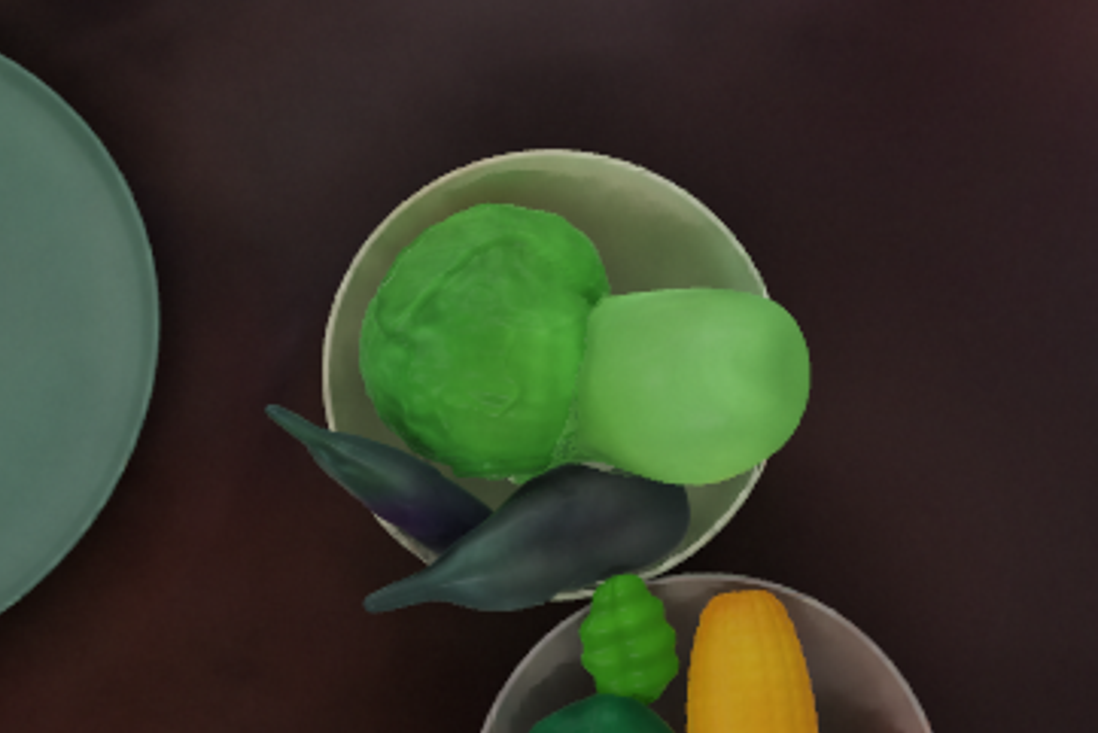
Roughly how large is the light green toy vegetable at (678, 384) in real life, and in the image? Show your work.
Physical size ≈ 8.3 cm
Edge pixels: (575, 377), (808, 394)
Size in pixels = √((808 − 575)² + (394 − 377)²) = 234 px
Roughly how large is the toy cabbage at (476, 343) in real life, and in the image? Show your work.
Physical size ≈ 9.8 cm
Edge pixels: (445, 464), (513, 204)
Size in pixels = √((513 − 445)² + (464 − 204)²) = 269 px
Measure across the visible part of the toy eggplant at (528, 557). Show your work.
Physical size ≈ 3.8 cm
Edge pixels: (508, 498), (544, 601)
Size in pixels = √((544 − 508)² + (601 − 498)²) = 109 px
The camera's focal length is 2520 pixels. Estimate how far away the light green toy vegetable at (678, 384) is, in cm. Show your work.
Depth = focal length × physical size ÷ size in pixels = 2520 × 8.3 ÷ 234 = 89.4 cm
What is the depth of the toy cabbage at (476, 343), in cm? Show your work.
Depth = focal length × physical size ÷ size in pixels = 2520 × 9.8 ÷ 269 = 91.8 cm
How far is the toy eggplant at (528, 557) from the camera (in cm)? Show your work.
Depth = focal length × physical size ÷ size in pixels = 2520 × 3.8 ÷ 109 = 87.9 cm
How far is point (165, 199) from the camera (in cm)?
99.8
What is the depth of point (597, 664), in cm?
89.3
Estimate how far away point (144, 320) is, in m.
0.964
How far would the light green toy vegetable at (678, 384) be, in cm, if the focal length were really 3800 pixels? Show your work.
Depth = focal length × physical size ÷ size in pixels = 3800 × 8.3 ÷ 234 = 134.8 cm
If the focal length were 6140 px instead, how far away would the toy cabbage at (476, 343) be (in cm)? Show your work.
Depth = focal length × physical size ÷ size in pixels = 6140 × 9.8 ÷ 269 = 223.7 cm
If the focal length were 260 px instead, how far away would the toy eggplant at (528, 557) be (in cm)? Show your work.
Depth = focal length × physical size ÷ size in pixels = 260 × 3.8 ÷ 109 = 9.1 cm
